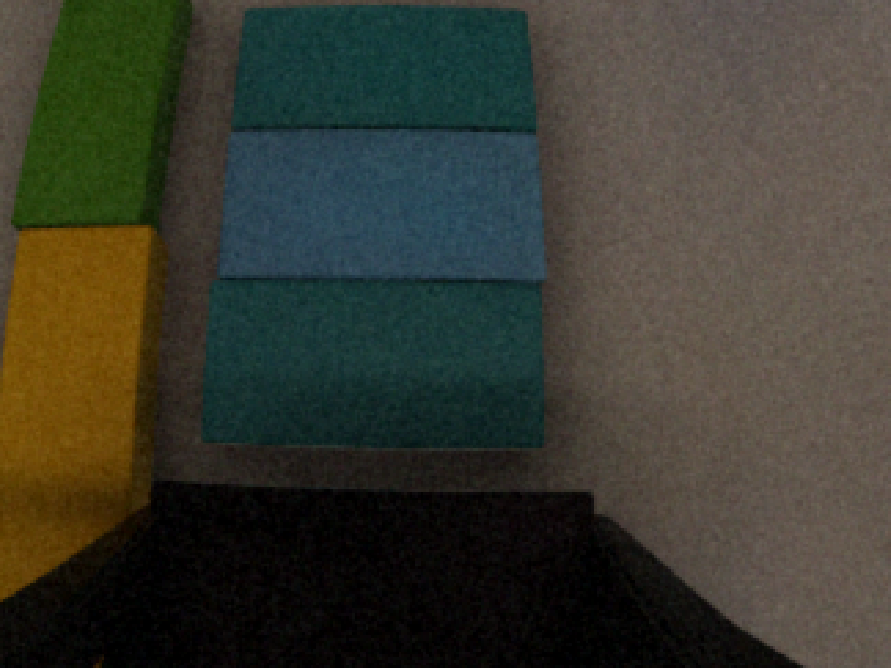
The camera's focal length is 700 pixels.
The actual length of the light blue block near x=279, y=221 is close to 6.2 cm.
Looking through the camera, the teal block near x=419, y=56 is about 13.9 cm away.
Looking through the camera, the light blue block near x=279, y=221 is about 13.3 cm away.
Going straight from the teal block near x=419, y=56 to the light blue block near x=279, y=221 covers 4.6 cm.
